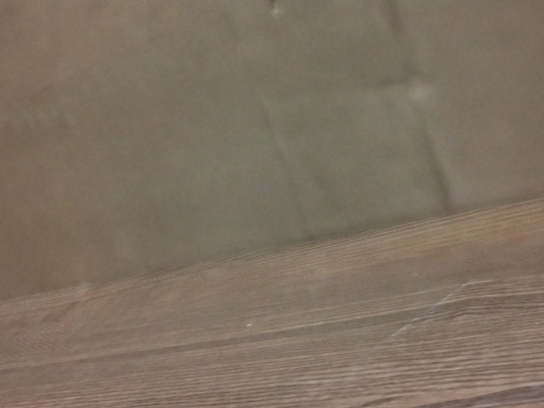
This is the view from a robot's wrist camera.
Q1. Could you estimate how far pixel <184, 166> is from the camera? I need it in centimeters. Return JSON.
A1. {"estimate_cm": 69.6}

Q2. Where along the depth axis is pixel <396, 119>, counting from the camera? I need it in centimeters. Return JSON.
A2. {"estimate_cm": 60.4}

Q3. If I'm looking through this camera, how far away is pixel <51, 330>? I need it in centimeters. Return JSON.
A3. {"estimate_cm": 72.4}

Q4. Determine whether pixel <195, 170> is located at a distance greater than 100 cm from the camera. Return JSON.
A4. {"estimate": false}

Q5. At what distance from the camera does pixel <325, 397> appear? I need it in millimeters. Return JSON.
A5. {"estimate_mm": 453}

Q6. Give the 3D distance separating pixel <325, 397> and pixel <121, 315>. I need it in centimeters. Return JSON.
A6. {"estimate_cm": 30.8}

